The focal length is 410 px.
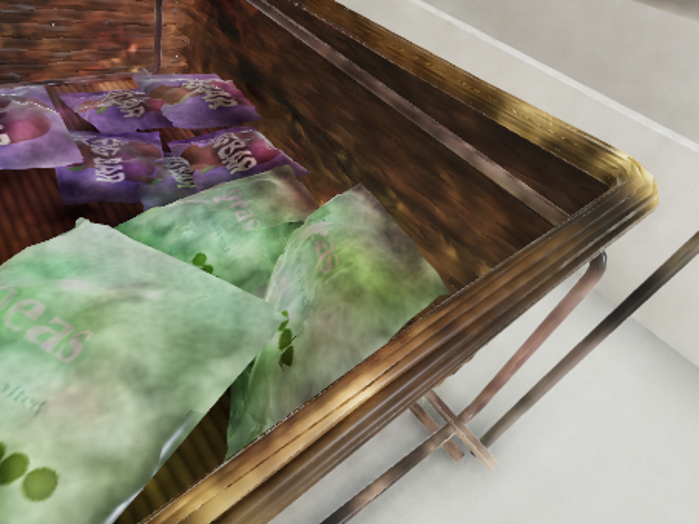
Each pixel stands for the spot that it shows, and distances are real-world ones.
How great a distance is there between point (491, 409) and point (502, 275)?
12.8 centimetres

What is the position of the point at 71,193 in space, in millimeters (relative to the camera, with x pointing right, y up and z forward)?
(-127, 31, 188)

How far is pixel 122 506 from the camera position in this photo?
95mm

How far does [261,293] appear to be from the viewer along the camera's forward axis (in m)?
0.160

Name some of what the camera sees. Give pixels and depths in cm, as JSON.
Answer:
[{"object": "tiered basket rack", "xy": [613, 321], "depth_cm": 13.6}, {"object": "purple snack packets", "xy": [25, 120], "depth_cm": 19.3}, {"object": "purple snack packet", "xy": [96, 105], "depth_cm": 23.7}]

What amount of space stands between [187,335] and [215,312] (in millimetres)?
12

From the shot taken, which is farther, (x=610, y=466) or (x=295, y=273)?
(x=610, y=466)

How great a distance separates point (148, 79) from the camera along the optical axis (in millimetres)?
258

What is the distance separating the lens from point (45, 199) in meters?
0.194

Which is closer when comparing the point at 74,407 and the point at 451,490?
the point at 74,407

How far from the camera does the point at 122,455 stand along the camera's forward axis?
99 millimetres

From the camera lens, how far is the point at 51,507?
90 mm

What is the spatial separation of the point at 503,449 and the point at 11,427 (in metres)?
0.176

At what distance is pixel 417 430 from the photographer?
0.584 feet

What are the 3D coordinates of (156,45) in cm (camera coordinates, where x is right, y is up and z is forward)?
(-13.2, 14.8, 28.0)

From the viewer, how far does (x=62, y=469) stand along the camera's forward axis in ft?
0.303

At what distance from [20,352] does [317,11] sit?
18.1 centimetres
